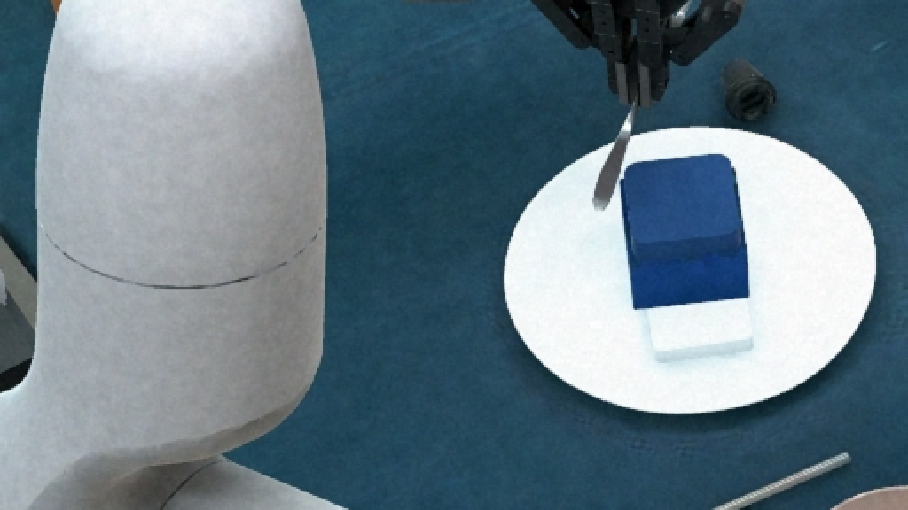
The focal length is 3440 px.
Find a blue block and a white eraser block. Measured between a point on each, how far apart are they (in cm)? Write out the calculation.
Blue block: pixel (699, 213), depth: about 190.1 cm
White eraser block: pixel (719, 330), depth: about 190.0 cm
Difference across the image: about 6.5 cm
Depth difference = 190.1 - 190.0 = 0.1 cm
Distance = sqrt(difference across the image^2 + depth difference^2) = sqrt(6.5^2 + 0.1^2) = 6.5 cm
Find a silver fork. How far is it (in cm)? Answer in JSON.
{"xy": [605, 195], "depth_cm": 189.0}
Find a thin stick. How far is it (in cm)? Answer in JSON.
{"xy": [843, 459], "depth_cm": 184.7}
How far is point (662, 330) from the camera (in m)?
1.904
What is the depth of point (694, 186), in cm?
191.3
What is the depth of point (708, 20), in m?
1.853
